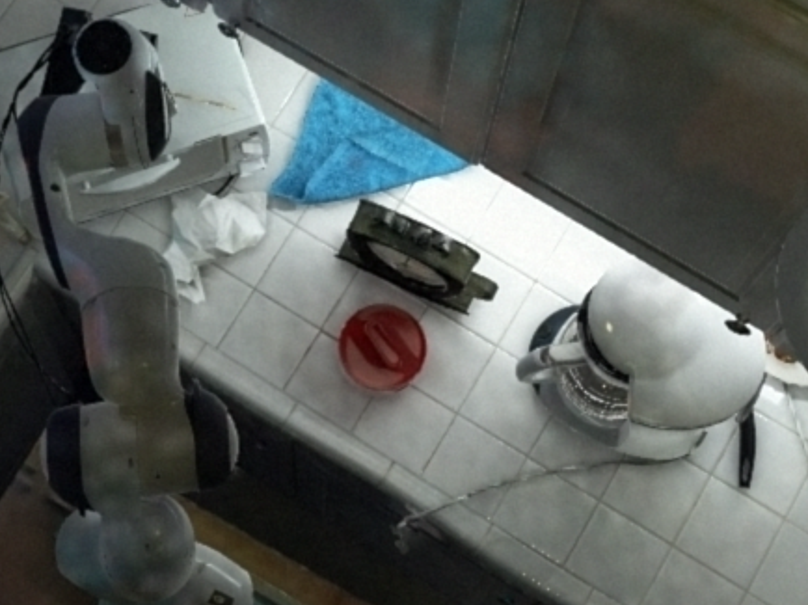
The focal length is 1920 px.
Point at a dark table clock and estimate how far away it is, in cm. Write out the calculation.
Pixel: (440, 255)
Edges: (348, 225), (495, 294)
Size in pixels = √((495 − 348)² + (294 − 225)²) = 162 px
True size ≈ 21.9 cm
Depth = focal length × true size / size in pixels = 1920 × 21.9 / 162 = 259.6 cm
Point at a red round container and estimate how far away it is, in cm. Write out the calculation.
Pixel: (388, 332)
Edges: (381, 303), (381, 396)
Size in pixels = 396 − 303 = 93 px
True size ≈ 12.7 cm
Depth = focal length × true size / size in pixels = 1920 × 12.7 / 93 = 262.2 cm
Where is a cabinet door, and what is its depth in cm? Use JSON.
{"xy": [719, 155], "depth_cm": 184.6}
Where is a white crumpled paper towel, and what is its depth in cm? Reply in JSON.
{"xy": [202, 239], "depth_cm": 274.7}
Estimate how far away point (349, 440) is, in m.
2.67
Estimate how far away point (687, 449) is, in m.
2.59
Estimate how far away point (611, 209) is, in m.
2.15
